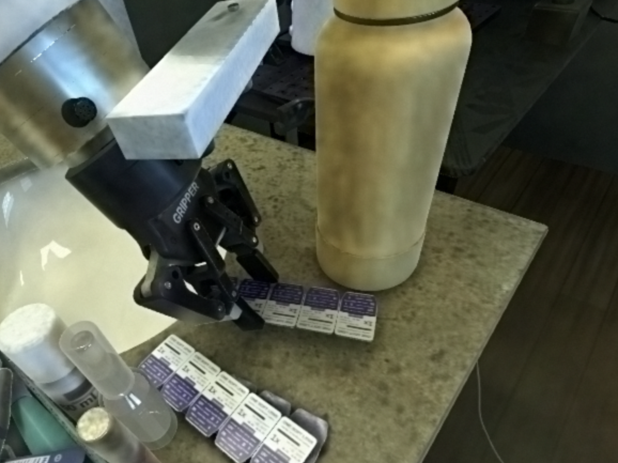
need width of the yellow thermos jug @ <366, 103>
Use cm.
~8.5 cm.

